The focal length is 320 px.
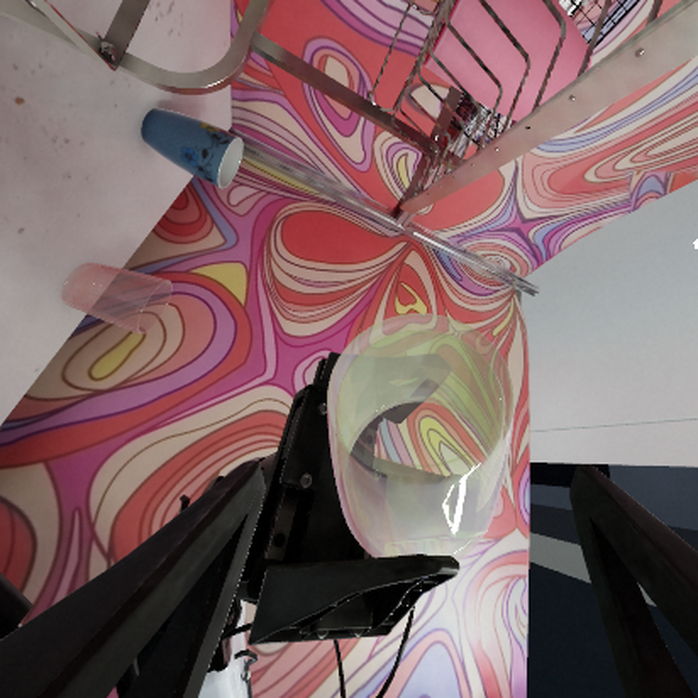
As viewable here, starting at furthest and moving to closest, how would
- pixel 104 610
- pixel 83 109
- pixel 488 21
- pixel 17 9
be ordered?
1. pixel 83 109
2. pixel 17 9
3. pixel 488 21
4. pixel 104 610

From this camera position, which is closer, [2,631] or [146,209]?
[2,631]

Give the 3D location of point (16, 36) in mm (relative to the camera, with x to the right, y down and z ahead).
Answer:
(-238, -251, 282)

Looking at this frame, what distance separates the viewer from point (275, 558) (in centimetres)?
18.3

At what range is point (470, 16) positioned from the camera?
0.466 ft

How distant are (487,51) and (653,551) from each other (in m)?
0.25

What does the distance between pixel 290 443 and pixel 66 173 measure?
407mm

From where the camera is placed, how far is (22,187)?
14.51 inches

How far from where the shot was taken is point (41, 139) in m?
0.35

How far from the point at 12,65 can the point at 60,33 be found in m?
0.08

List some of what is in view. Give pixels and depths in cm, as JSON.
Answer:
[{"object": "clear green cup", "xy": [410, 448], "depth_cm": 9.7}, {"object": "pink cup", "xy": [126, 299], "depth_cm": 50.1}, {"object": "blue mug", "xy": [209, 148], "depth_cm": 45.4}]

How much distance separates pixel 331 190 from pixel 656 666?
2.977 ft

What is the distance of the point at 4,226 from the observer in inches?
14.86

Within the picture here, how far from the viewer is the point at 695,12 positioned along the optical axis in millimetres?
40

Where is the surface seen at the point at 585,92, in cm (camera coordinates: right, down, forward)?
(7.8, -8.3, 7.2)

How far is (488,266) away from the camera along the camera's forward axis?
873 millimetres

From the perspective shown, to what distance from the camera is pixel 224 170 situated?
0.53 meters

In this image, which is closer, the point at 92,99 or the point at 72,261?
the point at 92,99
